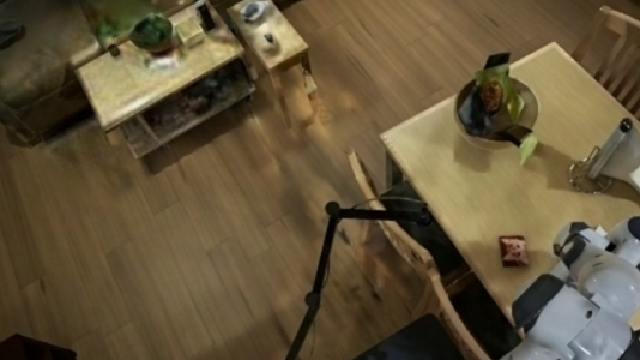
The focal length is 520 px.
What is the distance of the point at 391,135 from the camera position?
6.090 ft

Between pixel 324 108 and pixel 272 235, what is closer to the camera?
pixel 272 235

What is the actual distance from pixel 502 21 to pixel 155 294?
2.387 metres

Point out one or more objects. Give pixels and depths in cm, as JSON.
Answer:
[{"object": "white paper towel roll", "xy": [611, 156], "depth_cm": 156.8}]

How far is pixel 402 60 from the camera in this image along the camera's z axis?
295.2cm

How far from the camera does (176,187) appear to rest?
2.755m

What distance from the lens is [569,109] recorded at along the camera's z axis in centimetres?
181.7

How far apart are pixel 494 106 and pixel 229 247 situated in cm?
145.2

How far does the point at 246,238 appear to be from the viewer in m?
2.577

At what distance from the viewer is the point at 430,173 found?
1.771m

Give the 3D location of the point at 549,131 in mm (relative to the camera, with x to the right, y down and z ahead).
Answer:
(773, -164, 1789)

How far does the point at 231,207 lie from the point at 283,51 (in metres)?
0.827

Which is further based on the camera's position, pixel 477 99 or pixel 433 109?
pixel 433 109

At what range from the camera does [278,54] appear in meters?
2.398

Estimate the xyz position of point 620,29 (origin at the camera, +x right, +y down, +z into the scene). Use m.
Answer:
(1.049, -0.526, 1.865)

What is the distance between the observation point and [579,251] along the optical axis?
106.6 cm

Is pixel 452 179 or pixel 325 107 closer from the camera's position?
pixel 452 179

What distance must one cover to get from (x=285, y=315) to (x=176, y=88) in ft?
3.901
